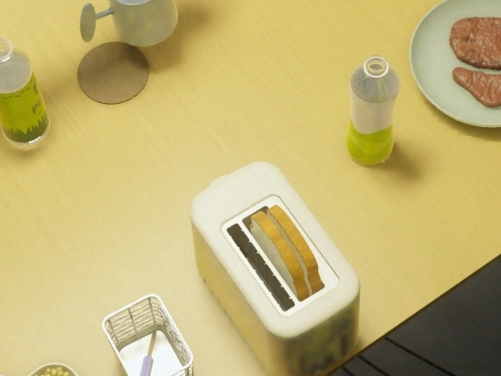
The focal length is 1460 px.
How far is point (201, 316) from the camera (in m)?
1.879
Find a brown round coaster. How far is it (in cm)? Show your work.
Position in the image: (104, 81)
Endpoints: (77, 73), (148, 73)
Span in pixels = 148 - 77 = 71 px
True span ≈ 10.2 cm
Depth = focal length · true span / span in pixels = 1460 · 10.2 / 71 = 209.7 cm
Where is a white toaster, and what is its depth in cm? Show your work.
Position in the image: (223, 227)
Endpoints: (215, 179), (338, 360)
Span in pixels = √((338 - 215)² + (360 - 179)²) = 219 px
True span ≈ 27.3 cm
Depth = focal length · true span / span in pixels = 1460 · 27.3 / 219 = 182.0 cm
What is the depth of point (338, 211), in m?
1.936
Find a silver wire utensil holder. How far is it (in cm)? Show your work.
Position in the image: (171, 346)
Endpoints: (121, 366), (181, 335)
Span in pixels = √((181 - 121)² + (366 - 335)²) = 68 px
True span ≈ 8.2 cm
Depth = focal length · true span / span in pixels = 1460 · 8.2 / 68 = 176.1 cm
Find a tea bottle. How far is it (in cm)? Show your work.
Position in the image: (380, 102)
Endpoints: (351, 108), (393, 110)
Span in pixels = √((393 - 351)² + (110 - 108)²) = 42 px
True span ≈ 5.5 cm
Depth = focal length · true span / span in pixels = 1460 · 5.5 / 42 = 191.2 cm
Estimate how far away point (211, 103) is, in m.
2.025
